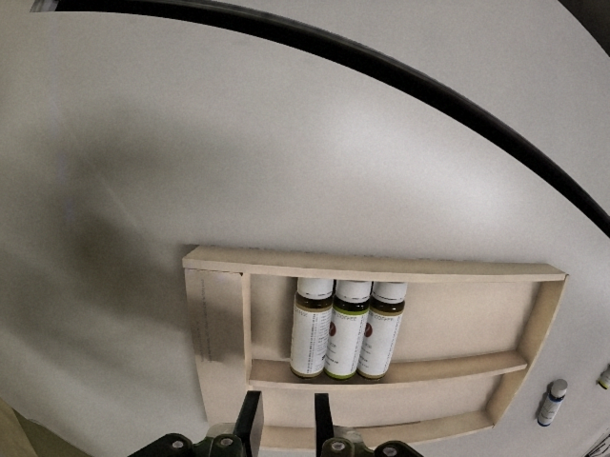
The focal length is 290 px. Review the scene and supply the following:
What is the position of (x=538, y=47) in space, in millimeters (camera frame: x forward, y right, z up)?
(146, 185, 143)

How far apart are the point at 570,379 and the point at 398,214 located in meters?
0.374

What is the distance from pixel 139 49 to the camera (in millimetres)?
149

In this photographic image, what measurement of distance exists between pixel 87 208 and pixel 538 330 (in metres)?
0.382

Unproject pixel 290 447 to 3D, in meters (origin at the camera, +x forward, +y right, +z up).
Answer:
(0.206, -0.013, -0.192)

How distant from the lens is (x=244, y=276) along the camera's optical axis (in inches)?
6.55

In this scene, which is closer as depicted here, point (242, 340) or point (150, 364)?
point (242, 340)

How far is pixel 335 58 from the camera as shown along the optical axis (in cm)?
25.1

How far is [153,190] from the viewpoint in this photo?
174 millimetres

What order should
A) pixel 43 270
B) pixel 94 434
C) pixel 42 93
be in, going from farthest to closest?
pixel 94 434
pixel 43 270
pixel 42 93

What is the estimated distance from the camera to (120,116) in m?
0.160

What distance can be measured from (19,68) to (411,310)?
0.391m

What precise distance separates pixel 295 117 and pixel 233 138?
40 millimetres

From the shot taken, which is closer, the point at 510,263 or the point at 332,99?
the point at 332,99

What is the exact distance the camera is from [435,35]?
14.9cm

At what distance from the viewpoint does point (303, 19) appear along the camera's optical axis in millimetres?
147

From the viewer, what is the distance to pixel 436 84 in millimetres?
164
